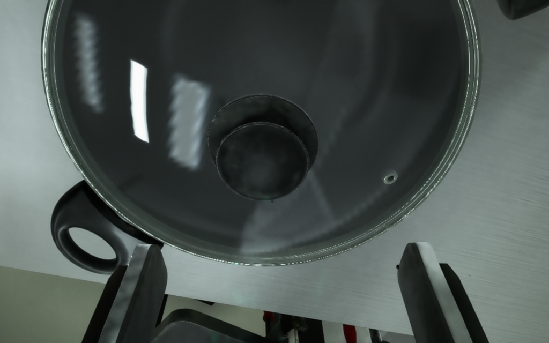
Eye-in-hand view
Let me know the depth of the spot at 306,320. Reply in plain English.
=> The distance from the camera to the spot at 306,320 is 704 mm.
Who's farther from the camera here, the spot at 218,143 or the spot at 506,44? Reply in plain English.
=> Between the spot at 218,143 and the spot at 506,44, the object deeper in the scene is the spot at 506,44.
Quick one: depth of the spot at 72,251? Reply in plain English.
=> Seen from the camera, the spot at 72,251 lies at a depth of 270 mm.
